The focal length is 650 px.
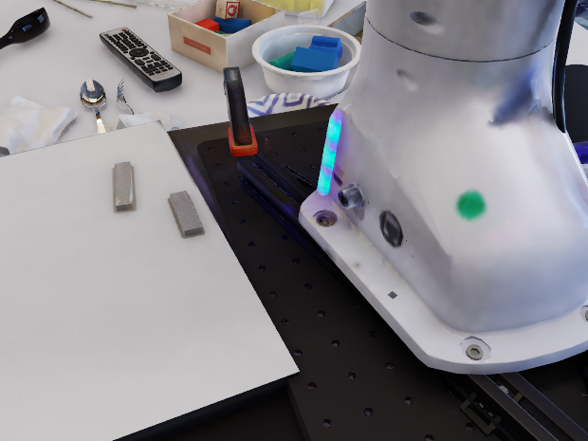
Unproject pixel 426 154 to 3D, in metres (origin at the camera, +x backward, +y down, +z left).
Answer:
(-0.368, -0.037, -0.074)

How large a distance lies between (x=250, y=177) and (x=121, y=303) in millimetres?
142

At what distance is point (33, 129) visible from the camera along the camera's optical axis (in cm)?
85.1

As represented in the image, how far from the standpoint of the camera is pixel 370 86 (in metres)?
0.39

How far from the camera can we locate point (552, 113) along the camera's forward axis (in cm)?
38.4

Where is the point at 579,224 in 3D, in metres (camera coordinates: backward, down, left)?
(-0.368, 0.002, -0.157)

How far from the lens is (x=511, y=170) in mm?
362

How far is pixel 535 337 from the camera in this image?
0.38 m

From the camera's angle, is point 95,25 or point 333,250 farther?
point 95,25

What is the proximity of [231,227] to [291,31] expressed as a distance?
1.856 feet

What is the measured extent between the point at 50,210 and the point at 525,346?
1.145 feet

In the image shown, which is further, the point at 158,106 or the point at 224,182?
the point at 158,106

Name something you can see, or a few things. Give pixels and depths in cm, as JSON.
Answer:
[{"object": "black silver remote", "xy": [157, 72], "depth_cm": 93.9}, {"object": "white napkin", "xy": [28, 130], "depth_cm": 84.6}]

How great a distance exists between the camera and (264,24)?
0.99 m

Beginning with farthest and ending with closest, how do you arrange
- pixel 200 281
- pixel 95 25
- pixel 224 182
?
pixel 95 25
pixel 224 182
pixel 200 281

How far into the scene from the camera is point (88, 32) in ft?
3.56

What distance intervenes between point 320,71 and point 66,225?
20.06 inches

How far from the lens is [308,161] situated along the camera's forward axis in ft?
1.82
